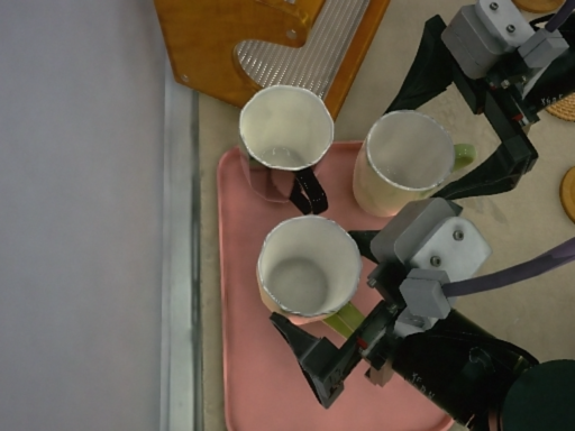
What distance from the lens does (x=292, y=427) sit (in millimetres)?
444

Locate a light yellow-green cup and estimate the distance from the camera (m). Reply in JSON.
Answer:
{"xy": [304, 273], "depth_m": 0.483}

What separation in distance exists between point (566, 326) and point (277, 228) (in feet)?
1.112

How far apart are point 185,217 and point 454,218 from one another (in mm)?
340

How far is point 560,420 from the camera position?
201 millimetres

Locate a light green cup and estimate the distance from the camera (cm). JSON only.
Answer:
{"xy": [408, 138], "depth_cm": 48.3}

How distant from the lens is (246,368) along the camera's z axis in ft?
1.499

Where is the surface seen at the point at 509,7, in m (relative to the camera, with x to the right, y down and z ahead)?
(0.146, -0.137, 0.315)

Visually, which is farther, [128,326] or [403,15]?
[403,15]

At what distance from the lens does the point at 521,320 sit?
50.0cm

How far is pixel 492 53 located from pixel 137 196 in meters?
0.281

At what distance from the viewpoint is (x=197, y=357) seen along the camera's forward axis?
47.6 cm

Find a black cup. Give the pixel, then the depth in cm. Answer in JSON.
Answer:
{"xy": [280, 137], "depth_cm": 50.5}

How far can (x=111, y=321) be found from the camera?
0.985 ft

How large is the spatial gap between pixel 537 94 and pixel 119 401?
373 mm

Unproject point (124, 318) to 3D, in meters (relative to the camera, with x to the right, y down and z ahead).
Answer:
(-0.113, 0.071, 0.332)

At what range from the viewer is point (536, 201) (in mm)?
546

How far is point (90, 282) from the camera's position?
261 millimetres

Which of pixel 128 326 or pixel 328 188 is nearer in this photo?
pixel 128 326

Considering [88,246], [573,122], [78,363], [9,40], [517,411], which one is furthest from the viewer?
[573,122]
